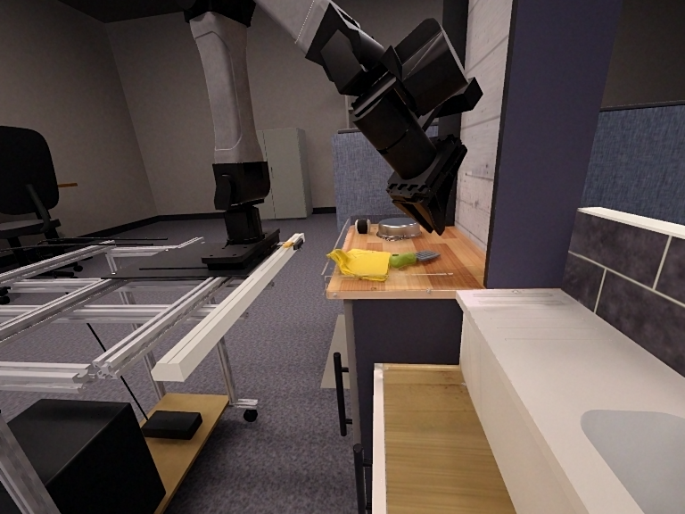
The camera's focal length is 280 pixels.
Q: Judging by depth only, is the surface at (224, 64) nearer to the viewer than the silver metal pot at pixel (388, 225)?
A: yes
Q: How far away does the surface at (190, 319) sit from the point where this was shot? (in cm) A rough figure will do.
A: 39 cm or so.
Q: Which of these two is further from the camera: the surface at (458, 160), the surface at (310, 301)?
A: Farther: the surface at (310, 301)
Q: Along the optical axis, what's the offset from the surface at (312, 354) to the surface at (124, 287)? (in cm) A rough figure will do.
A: -66 cm.
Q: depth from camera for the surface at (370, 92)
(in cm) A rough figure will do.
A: 31 cm or so.
